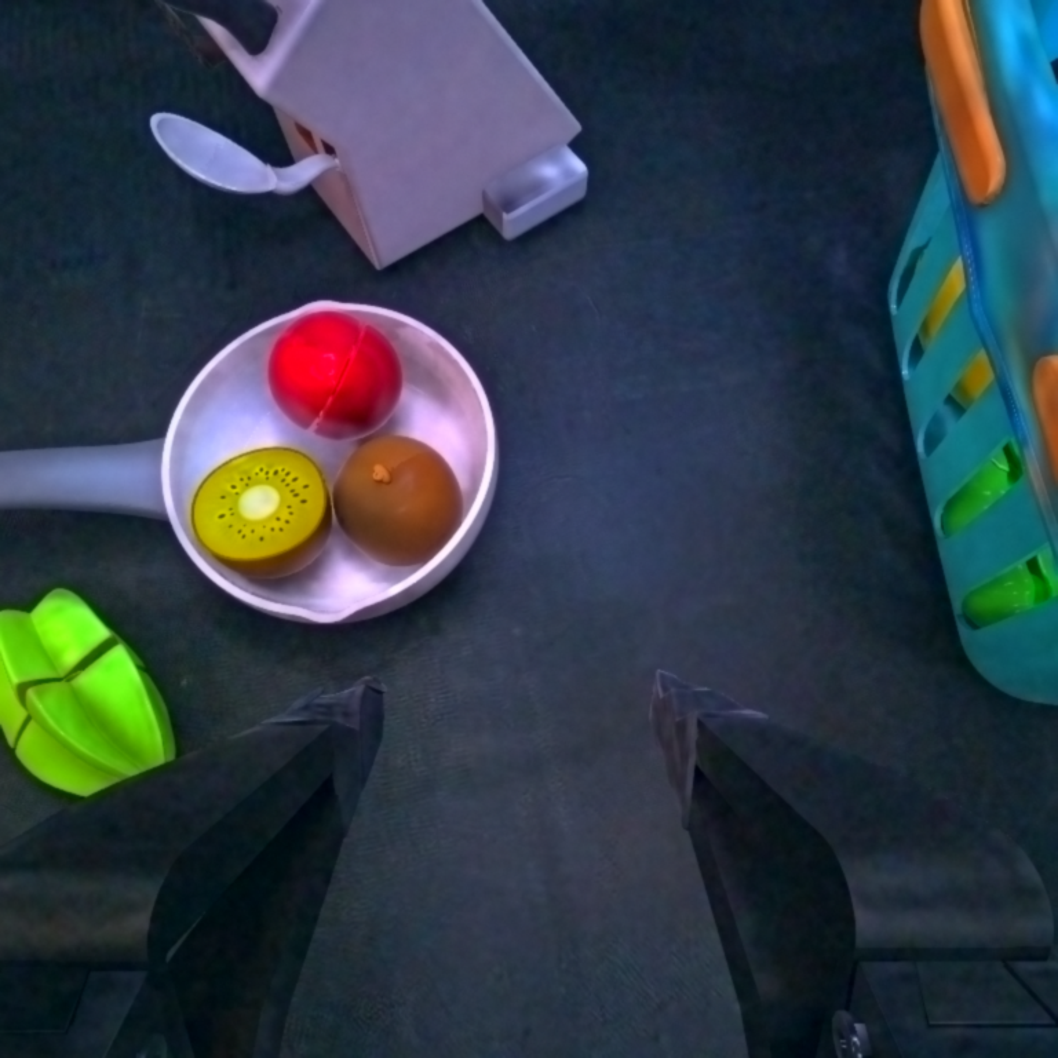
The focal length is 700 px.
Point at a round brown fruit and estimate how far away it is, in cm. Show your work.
Position in the image: (380, 506)
Edges: (354, 544), (442, 455)
Size in the image = √((442 - 354)² + (544 - 455)²) = 125 px
Actual size ≈ 4.4 cm
Depth = focal length × actual size / size in the image = 700 × 4.4 / 125 = 24.6 cm
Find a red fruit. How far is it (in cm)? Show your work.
Position in the image: (302, 354)
Edges: (282, 411), (332, 311)
Size in the image = √((332 - 282)² + (411 - 311)²) = 112 px
Actual size ≈ 4.0 cm
Depth = focal length × actual size / size in the image = 700 × 4.0 / 112 = 25.0 cm
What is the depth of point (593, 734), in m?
0.25
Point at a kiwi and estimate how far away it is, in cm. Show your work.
Position in the image: (251, 521)
Edges: (197, 537), (329, 493)
Size in the image = √((329 - 197)² + (537 - 493)²) = 139 px
Actual size ≈ 4.5 cm
Depth = focal length × actual size / size in the image = 700 × 4.5 / 139 = 22.7 cm
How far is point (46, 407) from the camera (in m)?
0.29
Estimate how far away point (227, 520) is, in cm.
23.7
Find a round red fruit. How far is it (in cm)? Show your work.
Position in the image: (347, 409)
Edges: (344, 440), (391, 344)
Size in the image = √((391 - 344)² + (440 - 344)²) = 107 px
Actual size ≈ 3.9 cm
Depth = focal length × actual size / size in the image = 700 × 3.9 / 107 = 25.5 cm
